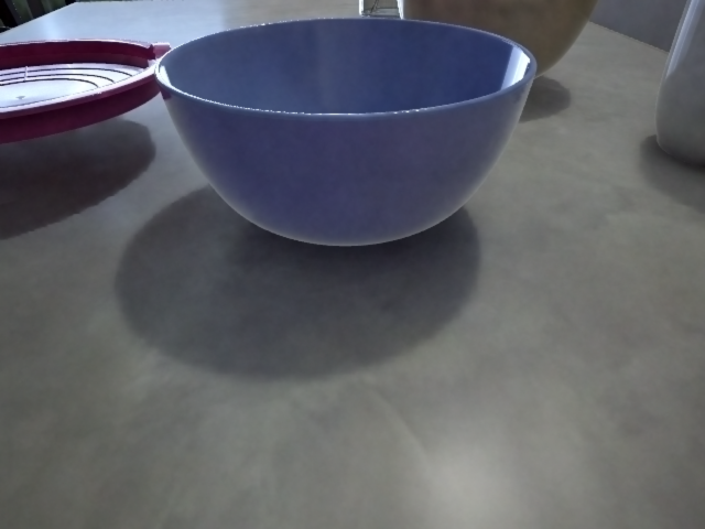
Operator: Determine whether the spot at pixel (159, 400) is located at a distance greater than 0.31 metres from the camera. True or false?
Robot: False.
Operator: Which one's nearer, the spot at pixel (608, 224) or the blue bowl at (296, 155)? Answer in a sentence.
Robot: Comparing how far the spot at pixel (608, 224) and the blue bowl at (296, 155) are from the camera, the nearer is the blue bowl at (296, 155).
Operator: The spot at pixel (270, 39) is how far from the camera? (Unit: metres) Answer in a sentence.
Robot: The distance from the camera to the spot at pixel (270, 39) is 0.243 metres.
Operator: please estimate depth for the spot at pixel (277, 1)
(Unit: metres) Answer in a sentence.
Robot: The distance between the lens and the spot at pixel (277, 1) is 0.765 metres.
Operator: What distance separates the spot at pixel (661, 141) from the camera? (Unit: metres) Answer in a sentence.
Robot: Looking through the camera, the spot at pixel (661, 141) is about 0.285 metres away.
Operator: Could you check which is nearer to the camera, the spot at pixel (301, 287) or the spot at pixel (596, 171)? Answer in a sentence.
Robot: Of the two, the spot at pixel (301, 287) and the spot at pixel (596, 171), the one nearest the camera is the spot at pixel (301, 287).
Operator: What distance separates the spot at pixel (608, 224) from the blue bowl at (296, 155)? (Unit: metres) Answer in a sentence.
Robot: The 3D distance between the spot at pixel (608, 224) and the blue bowl at (296, 155) comes to 0.160 metres.
